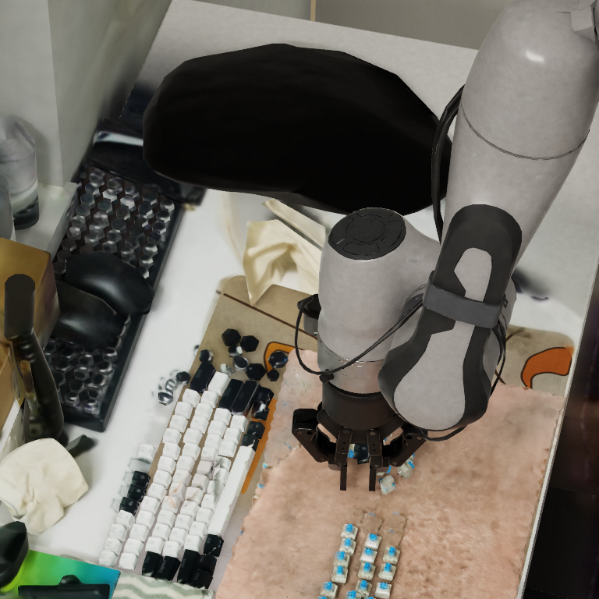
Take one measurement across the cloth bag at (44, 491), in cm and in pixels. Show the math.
True size ≈ 9.0 cm
Edge pixels: (15, 449), (63, 518)
Size in pixels = sqrt((63 - 15)^2 + (518 - 449)^2) = 84 px
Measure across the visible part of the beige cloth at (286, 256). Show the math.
True size ≈ 8.8 cm
Edge pixels: (242, 264), (320, 250)
Size in pixels = sqrt((320 - 242)^2 + (264 - 250)^2) = 79 px
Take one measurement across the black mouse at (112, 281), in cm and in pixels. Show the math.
True size ≈ 10.4 cm
Edge pixels: (68, 256), (151, 304)
Size in pixels = sqrt((151 - 68)^2 + (304 - 256)^2) = 96 px
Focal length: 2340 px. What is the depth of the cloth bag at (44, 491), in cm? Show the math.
Distance from the camera = focal length * true size / size in pixels = 2340 * 9.0 / 84 = 250.7 cm
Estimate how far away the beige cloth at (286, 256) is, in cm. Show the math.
Distance from the camera = focal length * true size / size in pixels = 2340 * 8.8 / 79 = 260.7 cm
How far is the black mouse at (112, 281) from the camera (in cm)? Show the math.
Distance from the camera = focal length * true size / size in pixels = 2340 * 10.4 / 96 = 253.5 cm
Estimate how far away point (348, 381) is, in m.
2.186
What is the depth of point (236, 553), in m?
2.335
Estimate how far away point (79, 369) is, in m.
2.464
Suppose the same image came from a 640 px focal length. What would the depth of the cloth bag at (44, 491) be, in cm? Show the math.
Distance from the camera = focal length * true size / size in pixels = 640 * 9.0 / 84 = 68.6 cm
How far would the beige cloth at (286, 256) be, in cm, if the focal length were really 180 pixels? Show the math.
Distance from the camera = focal length * true size / size in pixels = 180 * 8.8 / 79 = 20.1 cm
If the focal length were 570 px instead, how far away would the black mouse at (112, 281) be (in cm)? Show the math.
Distance from the camera = focal length * true size / size in pixels = 570 * 10.4 / 96 = 61.8 cm
